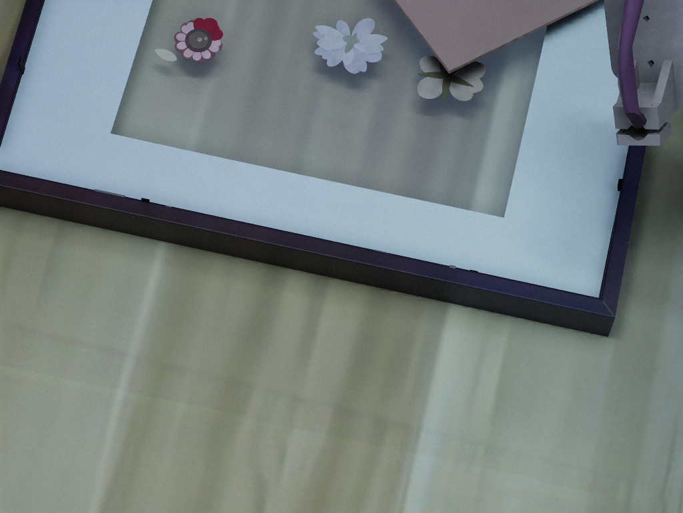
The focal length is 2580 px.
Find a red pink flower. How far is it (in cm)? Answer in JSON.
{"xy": [201, 36], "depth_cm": 127.4}
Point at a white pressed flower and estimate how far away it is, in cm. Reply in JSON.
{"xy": [338, 40], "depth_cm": 127.7}
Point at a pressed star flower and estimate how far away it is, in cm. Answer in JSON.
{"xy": [433, 71], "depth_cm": 127.3}
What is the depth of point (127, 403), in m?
1.21
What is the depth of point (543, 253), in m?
1.24
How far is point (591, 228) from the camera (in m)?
1.24
